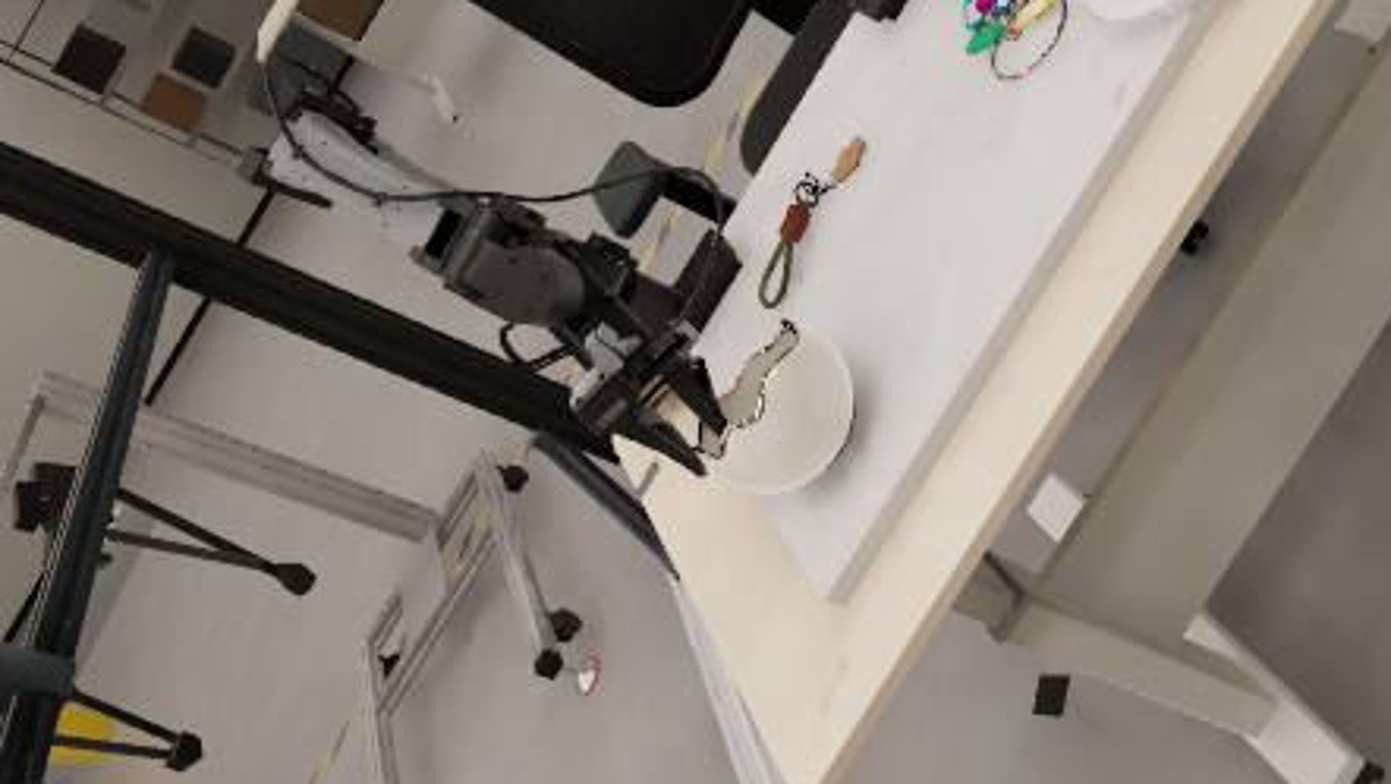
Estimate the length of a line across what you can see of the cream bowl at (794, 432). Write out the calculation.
True span: about 12.7 cm
Opposite edges: (732, 484), (837, 352)
Span in pixels = sqrt((837 - 732)^2 + (484 - 352)^2) = 169 px
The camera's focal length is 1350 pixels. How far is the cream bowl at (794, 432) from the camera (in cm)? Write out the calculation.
Depth = focal length * true span / span in pixels = 1350 * 12.7 / 169 = 101.4 cm
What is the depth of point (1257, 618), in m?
1.462
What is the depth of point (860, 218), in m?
1.198
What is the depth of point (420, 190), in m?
1.086
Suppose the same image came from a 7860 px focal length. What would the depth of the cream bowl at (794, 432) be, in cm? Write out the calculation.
Depth = focal length * true span / span in pixels = 7860 * 12.7 / 169 = 590.7 cm
